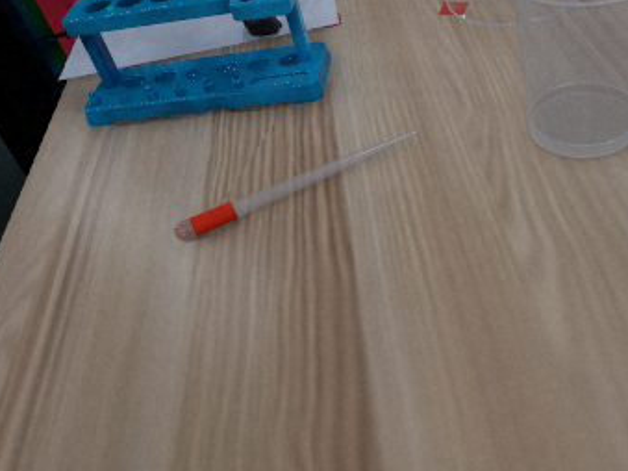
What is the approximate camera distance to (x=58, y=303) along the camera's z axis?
0.375m

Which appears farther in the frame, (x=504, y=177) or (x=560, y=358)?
(x=504, y=177)

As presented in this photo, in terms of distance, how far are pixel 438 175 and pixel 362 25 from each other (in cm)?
19.2

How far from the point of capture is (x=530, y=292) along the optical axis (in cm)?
30.4

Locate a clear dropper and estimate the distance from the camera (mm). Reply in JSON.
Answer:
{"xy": [193, 223], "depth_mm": 380}

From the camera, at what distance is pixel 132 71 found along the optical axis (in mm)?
515

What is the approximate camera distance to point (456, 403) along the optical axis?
27.6 centimetres

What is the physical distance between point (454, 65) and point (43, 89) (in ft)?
1.315

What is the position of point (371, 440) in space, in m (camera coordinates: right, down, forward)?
(0.023, 0.079, 0.274)

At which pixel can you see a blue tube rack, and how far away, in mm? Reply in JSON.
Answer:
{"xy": [269, 80], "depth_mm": 467}

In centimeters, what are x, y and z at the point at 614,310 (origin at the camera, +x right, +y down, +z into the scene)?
(12.7, 3.2, 28.6)

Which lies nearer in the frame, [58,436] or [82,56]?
[58,436]

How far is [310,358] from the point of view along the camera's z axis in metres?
0.310

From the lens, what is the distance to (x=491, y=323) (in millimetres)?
298

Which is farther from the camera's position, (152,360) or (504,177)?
(504,177)

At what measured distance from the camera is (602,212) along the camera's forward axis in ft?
1.073

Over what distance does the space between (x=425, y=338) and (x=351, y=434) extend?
52 millimetres

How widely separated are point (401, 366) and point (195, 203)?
6.68 inches

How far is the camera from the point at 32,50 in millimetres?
650
